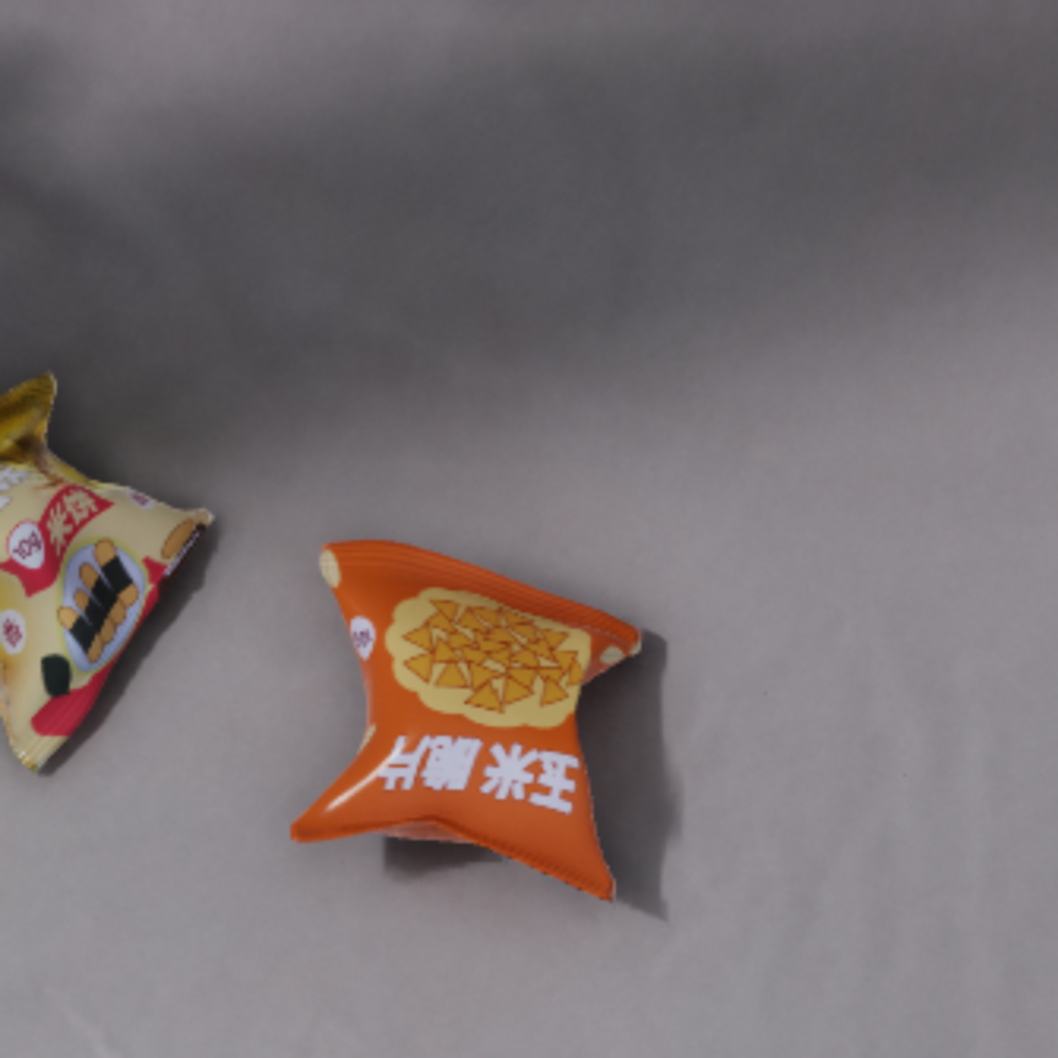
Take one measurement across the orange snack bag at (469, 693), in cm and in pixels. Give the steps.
Physical size ≈ 7.6 cm
Opposite edges: (454, 843), (483, 569)
Size in pixels = √((483 - 454)² + (843 - 569)²) = 276 px
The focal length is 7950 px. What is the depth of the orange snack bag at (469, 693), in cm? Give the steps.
Distance from the camera = focal length · physical size / size in pixels = 7950 · 7.6 / 276 = 218.9 cm
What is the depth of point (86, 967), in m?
2.13
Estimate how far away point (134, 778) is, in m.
2.14
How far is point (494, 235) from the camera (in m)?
2.19
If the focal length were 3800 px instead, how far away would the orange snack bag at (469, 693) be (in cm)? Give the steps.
Distance from the camera = focal length · physical size / size in pixels = 3800 · 7.6 / 276 = 104.6 cm
